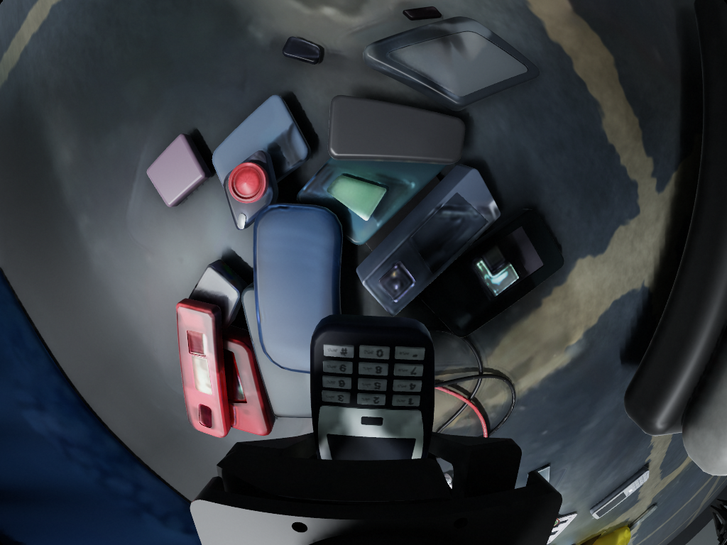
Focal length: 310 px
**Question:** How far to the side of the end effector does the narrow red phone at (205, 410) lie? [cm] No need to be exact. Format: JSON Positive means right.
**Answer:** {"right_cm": -13}

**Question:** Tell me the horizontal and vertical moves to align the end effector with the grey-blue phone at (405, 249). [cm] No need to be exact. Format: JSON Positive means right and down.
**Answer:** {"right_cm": 2, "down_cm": -11}

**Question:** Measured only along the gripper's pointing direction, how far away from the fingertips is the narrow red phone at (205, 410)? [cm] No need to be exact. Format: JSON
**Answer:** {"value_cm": 5}

